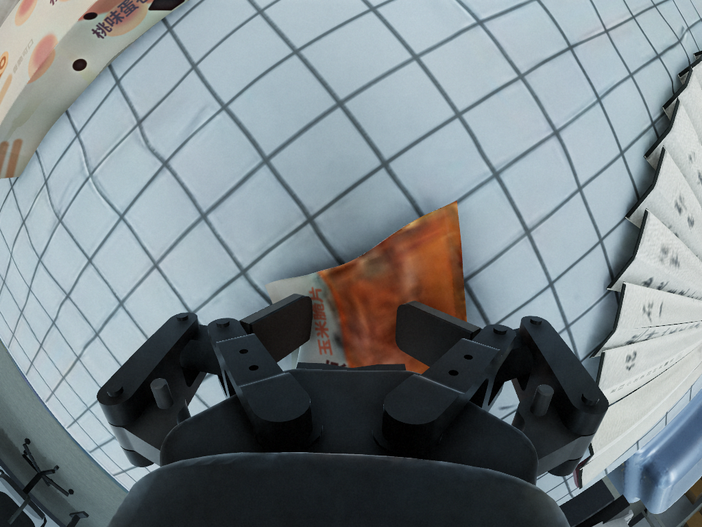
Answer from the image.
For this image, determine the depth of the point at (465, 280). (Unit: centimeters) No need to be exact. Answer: ~17 centimeters
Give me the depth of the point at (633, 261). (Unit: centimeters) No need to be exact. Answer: ~14 centimeters
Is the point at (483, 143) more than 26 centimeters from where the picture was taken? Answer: No
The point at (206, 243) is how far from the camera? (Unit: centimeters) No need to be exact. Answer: ~16 centimeters
